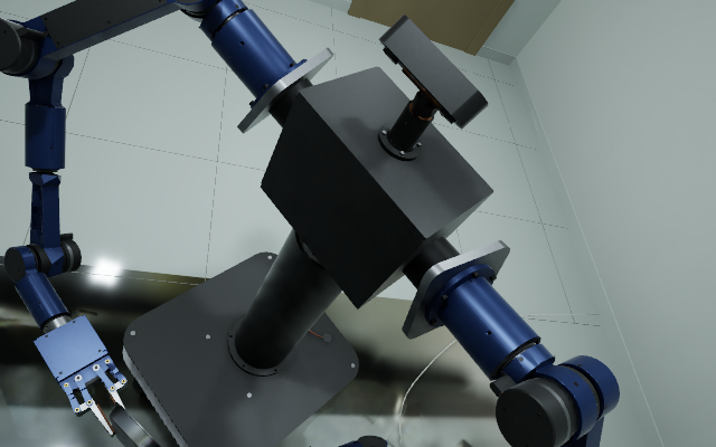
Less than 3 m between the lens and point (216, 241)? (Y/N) Y
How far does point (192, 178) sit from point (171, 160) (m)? 0.12 m
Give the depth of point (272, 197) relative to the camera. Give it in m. 0.90 m
